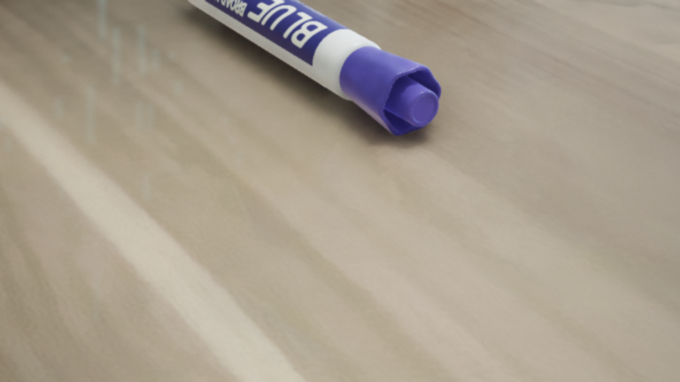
**Question:** Please compare pixel [360, 259] and the blue marker @ [282, 32] and say which is nearer to the camera.
**Answer:** Pixel [360, 259].

**Question:** Please compare pixel [109, 342] and pixel [344, 98] and say which is nearer to the camera.
**Answer:** Pixel [109, 342].

**Question:** Please compare pixel [60, 237] and pixel [658, 76] and say which is nearer to the camera.
**Answer:** Pixel [60, 237].

